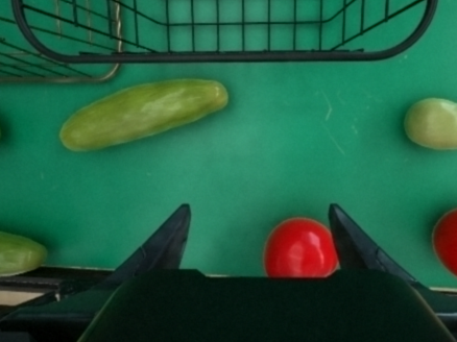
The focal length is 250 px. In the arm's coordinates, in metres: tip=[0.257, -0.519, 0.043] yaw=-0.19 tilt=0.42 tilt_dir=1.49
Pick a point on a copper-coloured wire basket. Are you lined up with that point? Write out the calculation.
Copper-coloured wire basket: at (85, 79)
Spot straight below the gripper: (265, 165)
Error right in the image ~ -0.185 m
Error up in the image ~ 0.089 m
Image right, in the arm's axes = (cos(yaw), sin(yaw)) = (cos(-0.19), sin(-0.19)) = (0.982, -0.189)
Image up, in the arm's axes = (-sin(yaw), cos(yaw)) = (0.189, 0.982)
Move = error right * image right + error up * image up = -0.185 * (0.982, -0.189) + 0.089 * (0.189, 0.982) = (-0.165, 0.122) m
Target = tip + move = (0.257, -0.519) + (-0.165, 0.122) = (0.092, -0.397) m
Length of the move = sqrt((-0.165)**2 + 0.122**2) = 0.205 m
Lined up (within 0.02 m)? 0.205 >= 0.02, so no
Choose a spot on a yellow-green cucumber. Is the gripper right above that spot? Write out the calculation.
Yellow-green cucumber: at (150, 116)
Spot straight below the gripper: (265, 165)
Error right in the image ~ -0.098 m
Error up in the image ~ 0.052 m
Image right, in the arm's axes = (cos(yaw), sin(yaw)) = (cos(-0.19), sin(-0.19)) = (0.982, -0.189)
Image up, in the arm's axes = (-sin(yaw), cos(yaw)) = (0.189, 0.982)
Move = error right * image right + error up * image up = -0.098 * (0.982, -0.189) + 0.052 * (0.189, 0.982) = (-0.086, 0.070) m
Target = tip + move = (0.257, -0.519) + (-0.086, 0.070) = (0.171, -0.449) m
Length of the move = sqrt((-0.086)**2 + 0.070**2) = 0.111 m
Lined up (within 0.02 m)? 0.111 >= 0.02, so no
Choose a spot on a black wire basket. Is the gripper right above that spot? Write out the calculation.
Black wire basket: at (154, 58)
Spot straight below the gripper: (265, 165)
Error right in the image ~ -0.055 m
Error up in the image ~ 0.085 m
Image right, in the arm's axes = (cos(yaw), sin(yaw)) = (cos(-0.19), sin(-0.19)) = (0.982, -0.189)
Image up, in the arm's axes = (-sin(yaw), cos(yaw)) = (0.189, 0.982)
Move = error right * image right + error up * image up = -0.055 * (0.982, -0.189) + 0.085 * (0.189, 0.982) = (-0.038, 0.094) m
Target = tip + move = (0.257, -0.519) + (-0.038, 0.094) = (0.219, -0.425) m
Length of the move = sqrt((-0.038)**2 + 0.094**2) = 0.101 m
Lined up (within 0.02 m)? 0.101 >= 0.02, so no
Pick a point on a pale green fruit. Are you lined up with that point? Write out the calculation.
Pale green fruit: at (439, 131)
Spot straight below the gripper: (265, 165)
Error right in the image ~ 0.148 m
Error up in the image ~ 0.040 m
Image right, in the arm's axes = (cos(yaw), sin(yaw)) = (cos(-0.19), sin(-0.19)) = (0.982, -0.189)
Image up, in the arm's axes = (-sin(yaw), cos(yaw)) = (0.189, 0.982)
Move = error right * image right + error up * image up = 0.148 * (0.982, -0.189) + 0.040 * (0.189, 0.982) = (0.153, 0.011) m
Target = tip + move = (0.257, -0.519) + (0.153, 0.011) = (0.410, -0.508) m
Length of the move = sqrt(0.153**2 + 0.011**2) = 0.153 m
Lined up (within 0.02 m)? 0.153 >= 0.02, so no
